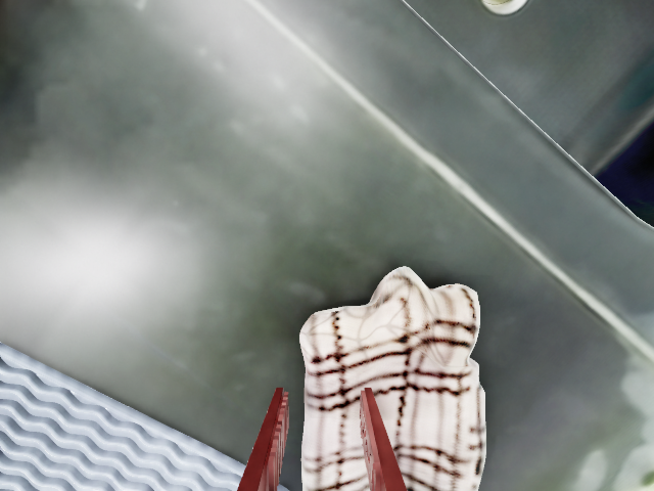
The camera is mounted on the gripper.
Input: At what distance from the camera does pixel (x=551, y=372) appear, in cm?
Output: 17.2 centimeters.
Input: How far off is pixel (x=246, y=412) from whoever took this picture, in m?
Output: 0.174 meters.
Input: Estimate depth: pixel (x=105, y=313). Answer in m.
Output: 0.166 meters.
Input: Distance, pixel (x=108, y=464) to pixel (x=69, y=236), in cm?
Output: 15.3 centimeters.
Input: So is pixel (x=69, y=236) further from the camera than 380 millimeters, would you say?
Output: No.
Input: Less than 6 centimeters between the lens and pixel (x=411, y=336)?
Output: No.
